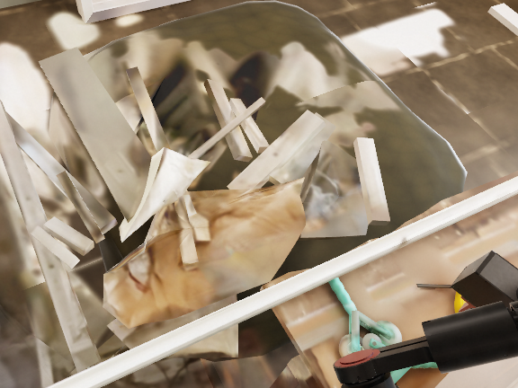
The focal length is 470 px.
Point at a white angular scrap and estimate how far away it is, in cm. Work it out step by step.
Position in the image: (178, 173)
Edge pixels: (119, 233), (184, 155)
Apparent size = √((184 − 119)² + (233 − 155)²) = 102 px
Actual size ≈ 26.9 cm
Distance = focal length × actual size / apparent size = 470 × 26.9 / 102 = 124.0 cm
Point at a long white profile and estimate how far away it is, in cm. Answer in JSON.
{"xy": [425, 225], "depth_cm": 89.6}
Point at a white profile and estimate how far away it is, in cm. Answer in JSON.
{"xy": [501, 11], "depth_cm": 137.7}
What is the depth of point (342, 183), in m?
1.35
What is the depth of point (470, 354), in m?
0.51
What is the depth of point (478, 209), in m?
0.94
